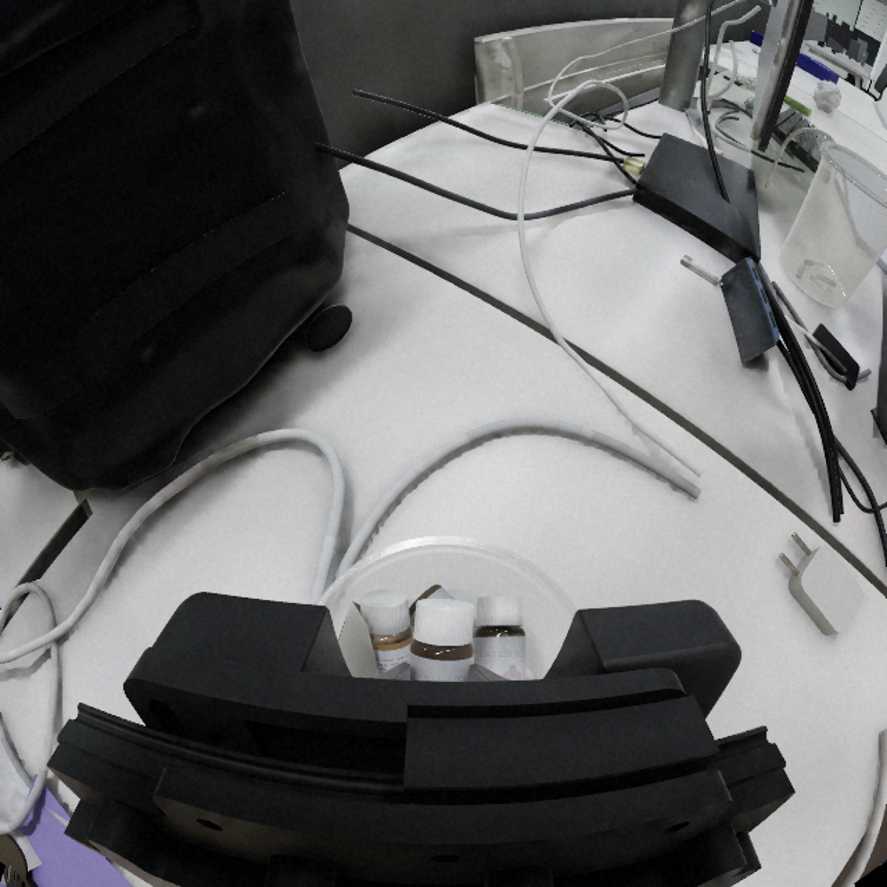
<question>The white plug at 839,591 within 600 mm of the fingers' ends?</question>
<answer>Yes</answer>
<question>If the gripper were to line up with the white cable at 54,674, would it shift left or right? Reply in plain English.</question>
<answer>Relative to the gripper, the white cable at 54,674 is on the left.</answer>
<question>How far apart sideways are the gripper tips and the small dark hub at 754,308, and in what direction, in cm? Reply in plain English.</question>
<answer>Compared with the fingertips, the small dark hub at 754,308 sits off to the side by 25.1 cm to the right.</answer>
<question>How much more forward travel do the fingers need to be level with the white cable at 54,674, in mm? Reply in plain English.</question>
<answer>Measured along the approach axis, the fingertips are short of the white cable at 54,674 by 24 mm.</answer>
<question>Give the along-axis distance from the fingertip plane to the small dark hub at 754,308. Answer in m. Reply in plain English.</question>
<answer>Moving straight along its axis, the tool tip reaches the level of the small dark hub at 754,308 after 0.201 m.</answer>
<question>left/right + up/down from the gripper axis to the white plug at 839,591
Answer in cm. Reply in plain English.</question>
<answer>To center the white plug at 839,591 on the tool axis, the gripper moves 25.2 cm to the right and 2.8 cm down.</answer>
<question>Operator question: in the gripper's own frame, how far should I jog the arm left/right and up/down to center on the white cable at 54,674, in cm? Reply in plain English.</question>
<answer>The alignment correction needed for the white cable at 54,674 in gripper coordinates is 27.5 cm to the left and 9.8 cm down.</answer>
